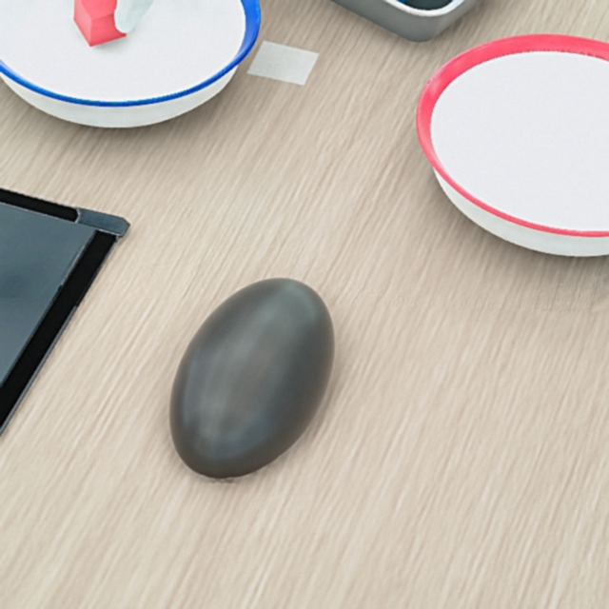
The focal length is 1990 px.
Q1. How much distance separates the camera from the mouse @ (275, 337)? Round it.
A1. 82cm.

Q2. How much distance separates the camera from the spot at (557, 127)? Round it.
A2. 97cm.

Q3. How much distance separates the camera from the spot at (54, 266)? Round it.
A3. 88cm.

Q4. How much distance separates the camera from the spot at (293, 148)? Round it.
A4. 96cm.

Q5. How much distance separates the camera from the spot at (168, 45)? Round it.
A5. 100cm.

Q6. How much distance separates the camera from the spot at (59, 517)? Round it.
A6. 79cm.

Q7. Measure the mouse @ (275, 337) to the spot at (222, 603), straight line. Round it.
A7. 12cm

